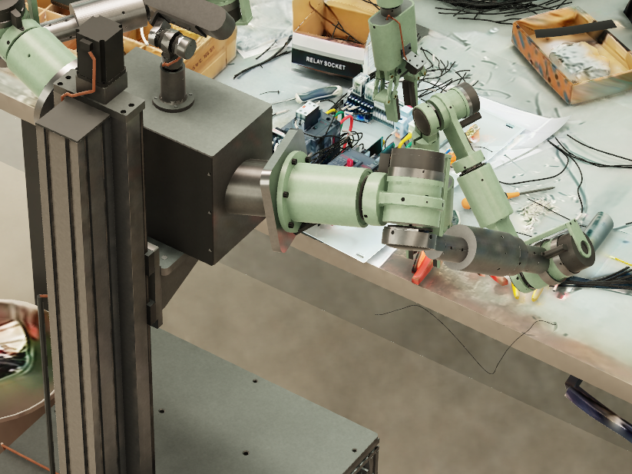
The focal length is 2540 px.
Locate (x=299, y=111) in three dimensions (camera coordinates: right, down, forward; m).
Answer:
(-0.031, -0.226, 4.605)

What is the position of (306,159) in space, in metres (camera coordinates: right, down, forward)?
(-0.015, -0.123, 4.034)

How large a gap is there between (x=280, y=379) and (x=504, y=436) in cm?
47.9

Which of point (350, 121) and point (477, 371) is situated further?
point (477, 371)

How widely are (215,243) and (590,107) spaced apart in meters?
1.12

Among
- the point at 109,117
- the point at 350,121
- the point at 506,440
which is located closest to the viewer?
the point at 109,117

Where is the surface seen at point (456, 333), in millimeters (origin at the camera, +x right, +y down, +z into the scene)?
(296, 202, 5349)

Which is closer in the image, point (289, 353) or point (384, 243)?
point (384, 243)

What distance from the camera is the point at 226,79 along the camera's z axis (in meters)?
4.94

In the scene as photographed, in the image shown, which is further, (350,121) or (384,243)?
(350,121)

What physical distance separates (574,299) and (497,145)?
1.424ft

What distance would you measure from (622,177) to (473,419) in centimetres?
68.6

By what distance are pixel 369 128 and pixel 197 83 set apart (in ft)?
2.60

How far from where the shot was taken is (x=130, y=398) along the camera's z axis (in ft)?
13.73

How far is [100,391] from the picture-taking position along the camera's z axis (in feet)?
13.53

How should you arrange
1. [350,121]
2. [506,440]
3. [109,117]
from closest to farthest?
1. [109,117]
2. [350,121]
3. [506,440]

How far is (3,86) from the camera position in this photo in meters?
4.92

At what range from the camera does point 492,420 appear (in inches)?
202.77

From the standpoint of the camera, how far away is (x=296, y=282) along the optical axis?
546.4cm

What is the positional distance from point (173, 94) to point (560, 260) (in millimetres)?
702

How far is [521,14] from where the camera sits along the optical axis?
5124 mm

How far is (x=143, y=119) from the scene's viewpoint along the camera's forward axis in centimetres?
400.2

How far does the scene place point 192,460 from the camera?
4.54 meters
